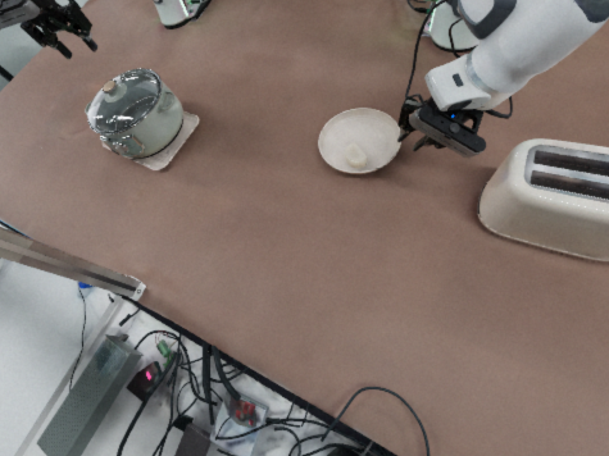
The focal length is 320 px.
Query: Compared with the white plate @ x=345, y=132, is point x=85, y=121 closer to the camera?
Result: No.
Query: Any idea how far the light green pot @ x=150, y=133 is from the white tray @ x=191, y=122? No need to be exact.
Result: Close to 16 centimeters.
Query: Is the white tray @ x=191, y=122 farther from the camera than point x=312, y=327?
Result: Yes.
Query: the depth at the clear glass pot lid @ x=137, y=83? No need to be exact.
Result: 81 centimeters.
Query: Based on this photo, what's the distance between the white plate @ x=345, y=132 and point x=312, y=327? No need to be exact.
Result: My estimate is 49 centimeters.
